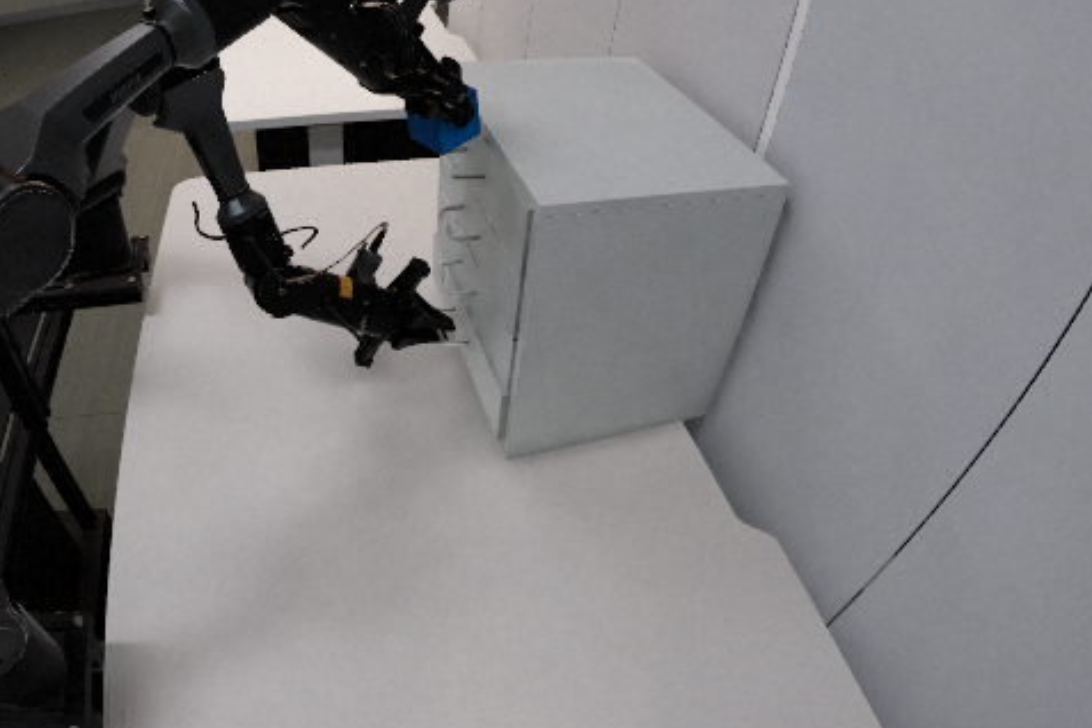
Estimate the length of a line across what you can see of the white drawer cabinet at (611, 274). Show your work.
Physical span ≈ 46.9 cm
Endpoints: (611, 57), (611, 436)
Span in pixels = 436 - 57 = 379 px
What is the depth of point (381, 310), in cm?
77.1
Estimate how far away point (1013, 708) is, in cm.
37.4
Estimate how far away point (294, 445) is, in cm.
75.4
